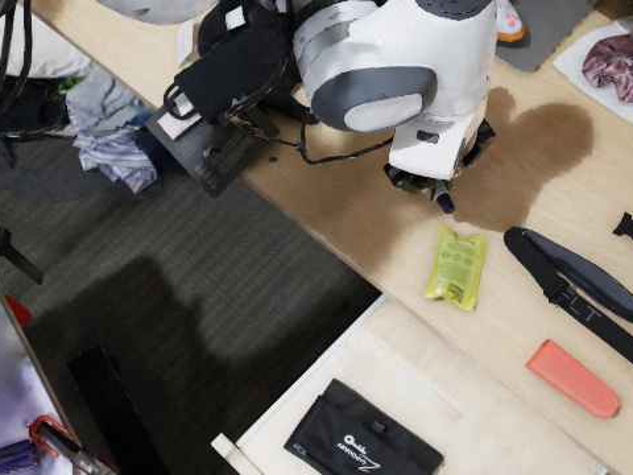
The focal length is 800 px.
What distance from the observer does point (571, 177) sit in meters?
1.007

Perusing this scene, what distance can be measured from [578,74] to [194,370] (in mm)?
1052

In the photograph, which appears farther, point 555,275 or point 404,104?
point 555,275

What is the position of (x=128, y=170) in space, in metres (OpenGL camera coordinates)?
(-0.450, 0.160, -1.945)

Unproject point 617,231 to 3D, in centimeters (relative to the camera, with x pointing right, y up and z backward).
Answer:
(36.9, 0.7, -96.6)

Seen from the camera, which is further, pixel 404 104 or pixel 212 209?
pixel 212 209

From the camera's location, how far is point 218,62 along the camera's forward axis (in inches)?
41.83

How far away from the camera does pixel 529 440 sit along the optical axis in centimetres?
95.4

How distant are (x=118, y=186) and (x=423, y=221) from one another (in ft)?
3.704

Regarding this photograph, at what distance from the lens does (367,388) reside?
99.9 centimetres

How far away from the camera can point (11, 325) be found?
92.6 centimetres

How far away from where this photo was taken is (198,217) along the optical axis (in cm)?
190.1

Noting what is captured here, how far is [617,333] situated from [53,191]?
1.465 metres

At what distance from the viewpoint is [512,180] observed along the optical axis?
1.014 metres

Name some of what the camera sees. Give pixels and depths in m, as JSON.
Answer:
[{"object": "black strap", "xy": [545, 253], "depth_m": 0.937}, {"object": "yellow green translucent packet", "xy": [464, 260], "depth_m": 0.958}, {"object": "black pouch", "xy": [339, 434], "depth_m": 0.961}, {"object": "red case", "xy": [546, 359], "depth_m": 0.900}]

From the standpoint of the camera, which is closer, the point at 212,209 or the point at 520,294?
the point at 520,294

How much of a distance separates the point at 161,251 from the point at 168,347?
23.4 centimetres

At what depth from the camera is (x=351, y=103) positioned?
0.680m
